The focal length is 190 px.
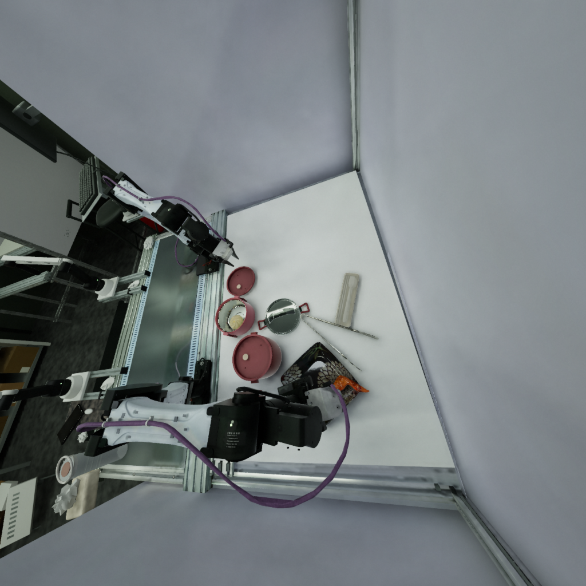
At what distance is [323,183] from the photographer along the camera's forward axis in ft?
3.046

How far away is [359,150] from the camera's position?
830mm

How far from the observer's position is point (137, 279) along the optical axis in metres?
1.115

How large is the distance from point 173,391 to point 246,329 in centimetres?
30.9

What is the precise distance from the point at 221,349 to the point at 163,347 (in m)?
0.323

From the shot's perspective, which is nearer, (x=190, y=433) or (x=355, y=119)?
(x=190, y=433)

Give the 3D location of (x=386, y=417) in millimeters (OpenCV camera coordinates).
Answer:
(269, 358, 542)

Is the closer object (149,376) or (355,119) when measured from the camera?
(355,119)

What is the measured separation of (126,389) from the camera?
0.335 metres

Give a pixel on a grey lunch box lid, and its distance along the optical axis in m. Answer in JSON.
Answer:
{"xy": [281, 311], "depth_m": 0.703}

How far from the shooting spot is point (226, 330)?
0.759 metres

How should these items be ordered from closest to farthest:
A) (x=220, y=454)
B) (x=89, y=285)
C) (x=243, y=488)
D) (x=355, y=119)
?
(x=220, y=454)
(x=243, y=488)
(x=355, y=119)
(x=89, y=285)

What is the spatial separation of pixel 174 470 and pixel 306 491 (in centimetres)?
47.2

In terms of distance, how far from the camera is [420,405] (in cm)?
52.8

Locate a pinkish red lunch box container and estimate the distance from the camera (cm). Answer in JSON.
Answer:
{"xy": [223, 310], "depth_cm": 79.8}

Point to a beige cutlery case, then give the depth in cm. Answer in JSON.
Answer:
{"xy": [349, 298], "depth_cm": 66.9}

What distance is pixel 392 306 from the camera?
0.639 metres

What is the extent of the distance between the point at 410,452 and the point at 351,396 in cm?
18.9

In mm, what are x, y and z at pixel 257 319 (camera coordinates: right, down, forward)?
(-148, 108, 782)

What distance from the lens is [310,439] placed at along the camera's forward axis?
0.957 ft

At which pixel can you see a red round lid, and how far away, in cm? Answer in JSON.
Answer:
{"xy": [257, 363], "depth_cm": 62.1}
